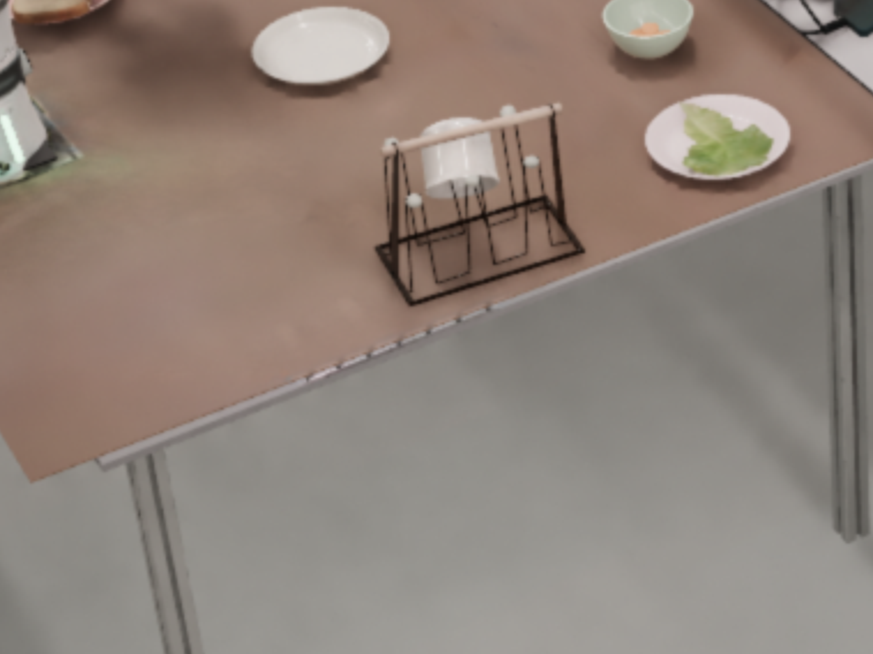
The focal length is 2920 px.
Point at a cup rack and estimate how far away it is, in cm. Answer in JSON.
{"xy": [411, 146], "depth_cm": 346.0}
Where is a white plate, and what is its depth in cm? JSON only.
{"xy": [293, 40], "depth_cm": 400.6}
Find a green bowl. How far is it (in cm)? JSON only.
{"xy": [623, 10], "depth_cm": 396.3}
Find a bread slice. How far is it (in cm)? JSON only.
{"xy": [51, 3], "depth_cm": 403.7}
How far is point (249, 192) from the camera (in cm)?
371.7
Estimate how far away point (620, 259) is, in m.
3.57
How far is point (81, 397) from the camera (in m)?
3.39
